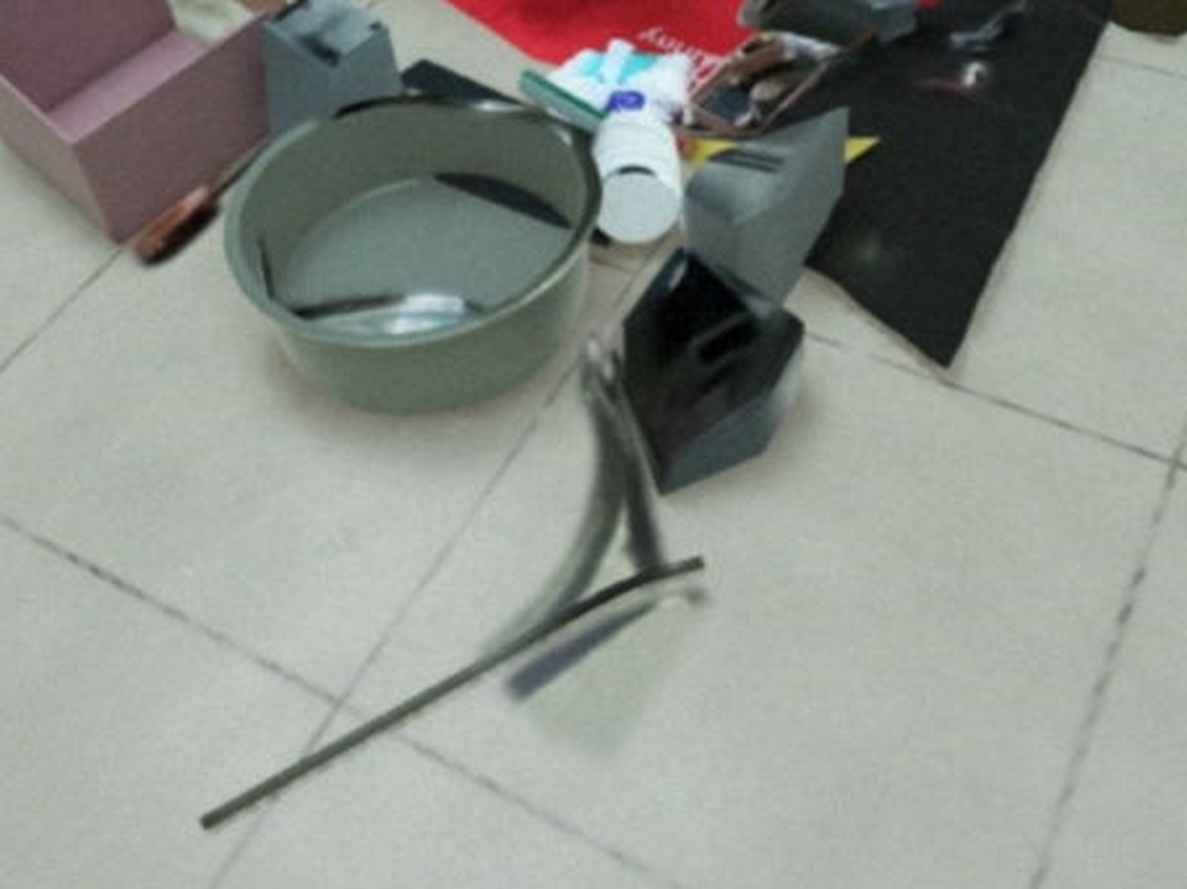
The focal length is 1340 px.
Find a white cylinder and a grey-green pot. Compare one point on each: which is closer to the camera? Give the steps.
White cylinder: pixel (637, 168), depth ≈ 100.0 cm
Grey-green pot: pixel (350, 186), depth ≈ 110.6 cm
Comparison: 100.0 < 110.6
Closer to the camera: white cylinder
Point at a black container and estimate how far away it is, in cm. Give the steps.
Position in the image: (723, 387)
Edges: (644, 456), (758, 289)
Size in the image = √((758 − 644)² + (456 − 289)²) = 202 px
Real size ≈ 14.6 cm
Distance from the camera = focal length × real size ÷ size in the image = 1340 × 14.6 ÷ 202 = 96.9 cm
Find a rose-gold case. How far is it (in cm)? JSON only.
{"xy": [716, 110], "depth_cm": 115.4}
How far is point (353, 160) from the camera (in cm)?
108.8
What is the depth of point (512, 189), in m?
1.105
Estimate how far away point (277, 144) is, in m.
1.033
